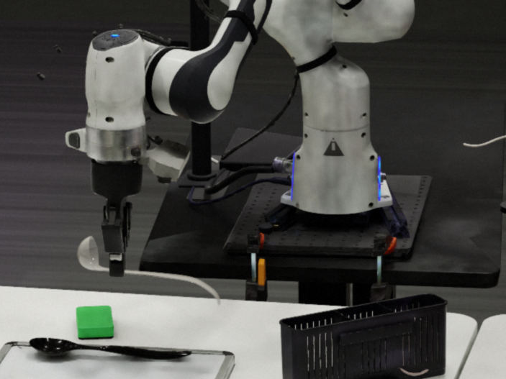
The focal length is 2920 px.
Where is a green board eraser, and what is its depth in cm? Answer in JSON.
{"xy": [101, 323], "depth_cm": 454.1}
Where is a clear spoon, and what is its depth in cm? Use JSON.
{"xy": [86, 261], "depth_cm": 426.8}
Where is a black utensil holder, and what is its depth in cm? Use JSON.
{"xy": [351, 344], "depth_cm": 425.8}
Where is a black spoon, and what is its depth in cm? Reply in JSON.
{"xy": [62, 346], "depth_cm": 444.7}
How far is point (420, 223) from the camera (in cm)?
494.0
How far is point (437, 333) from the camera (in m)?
4.36
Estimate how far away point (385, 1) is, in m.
4.70
